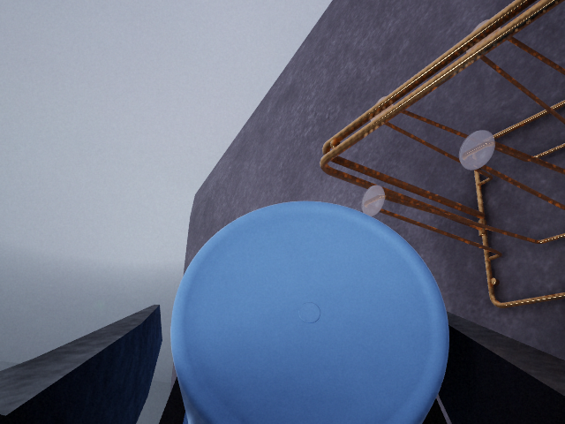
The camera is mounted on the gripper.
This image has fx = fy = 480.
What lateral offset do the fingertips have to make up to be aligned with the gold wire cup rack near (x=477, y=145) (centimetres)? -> From here, 9.4 cm to the right.
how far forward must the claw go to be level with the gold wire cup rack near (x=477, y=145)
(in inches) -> About 5.0 in, forward only.
